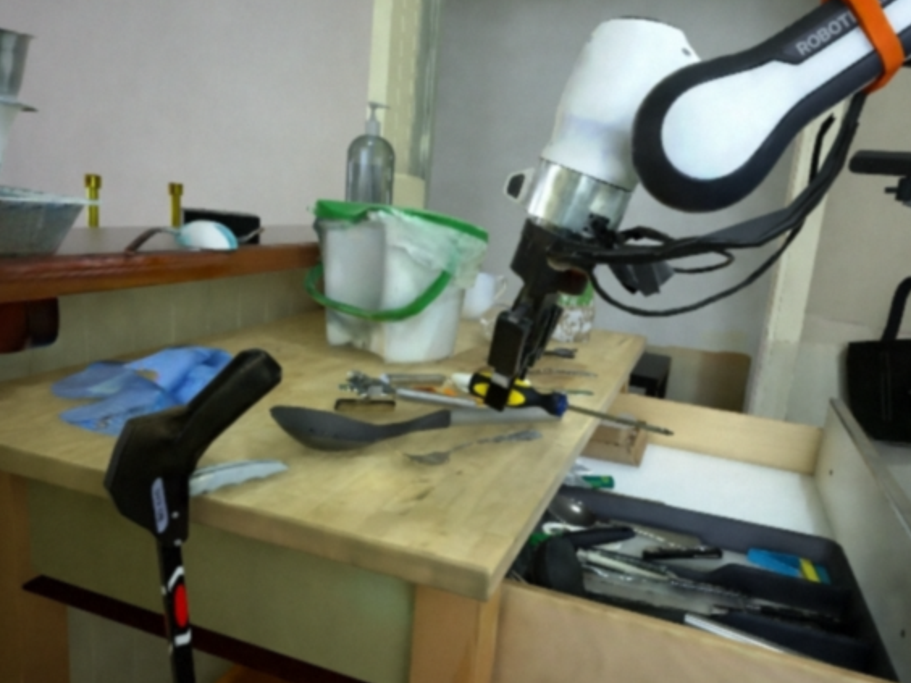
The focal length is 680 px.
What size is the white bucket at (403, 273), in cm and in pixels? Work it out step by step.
Actual size ~ 27.7 cm
Opposite edges: (305, 276), (466, 290)
Size in the image = sqrt((466 - 305)**2 + (290 - 276)**2) = 162 px
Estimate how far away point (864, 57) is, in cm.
43.3
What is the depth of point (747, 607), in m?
0.776
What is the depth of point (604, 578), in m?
0.805
